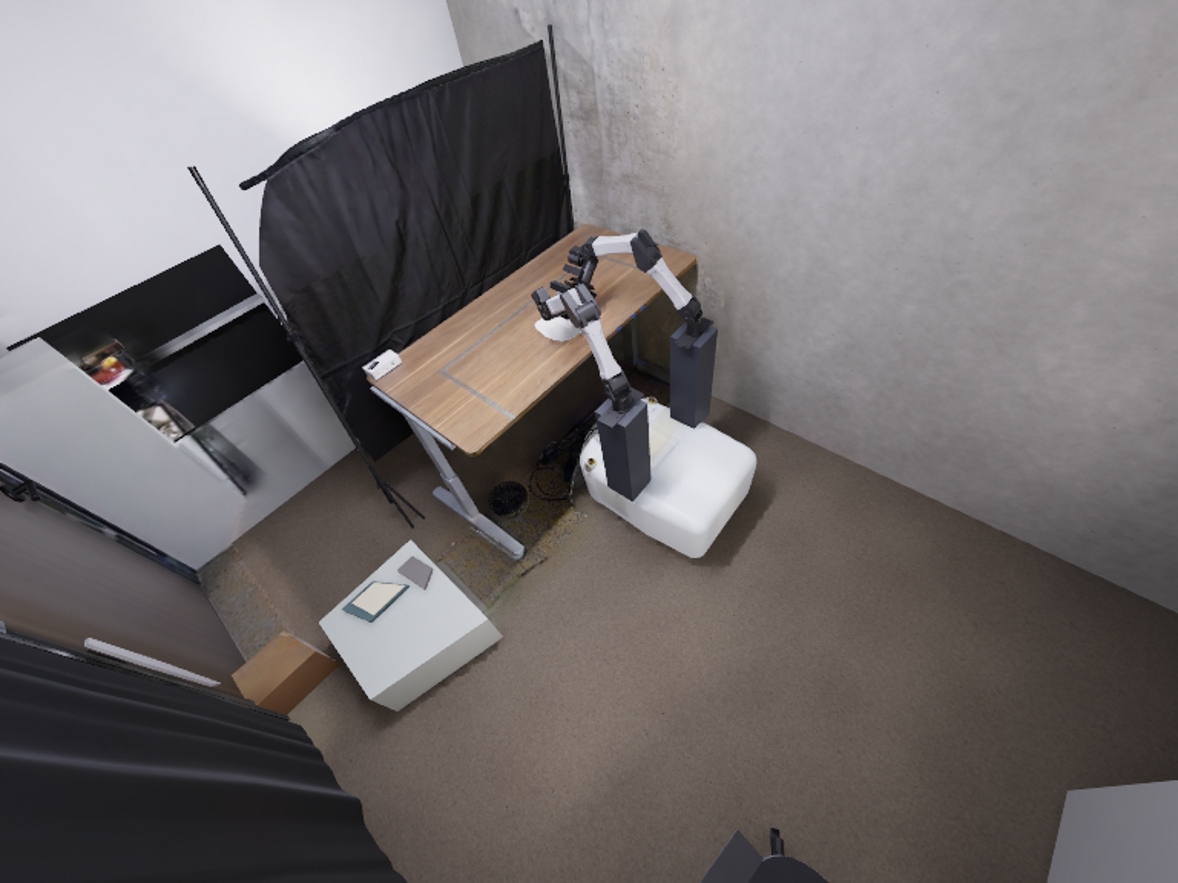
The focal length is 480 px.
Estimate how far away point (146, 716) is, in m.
1.284
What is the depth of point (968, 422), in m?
1.960
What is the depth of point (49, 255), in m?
1.752
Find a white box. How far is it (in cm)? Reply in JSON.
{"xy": [413, 653], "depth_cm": 191.7}
